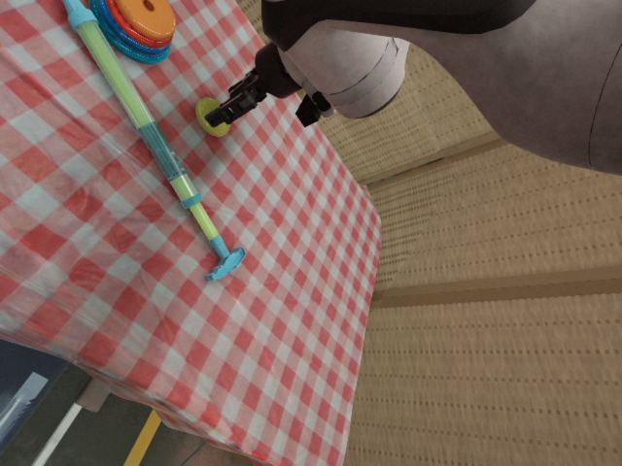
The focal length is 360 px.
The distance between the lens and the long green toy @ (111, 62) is 46.2 centimetres.
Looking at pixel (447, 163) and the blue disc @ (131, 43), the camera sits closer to the blue disc @ (131, 43).
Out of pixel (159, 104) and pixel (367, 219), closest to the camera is pixel (159, 104).
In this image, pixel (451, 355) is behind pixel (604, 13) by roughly 79.5 centimetres.
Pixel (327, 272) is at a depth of 80.5 centimetres.
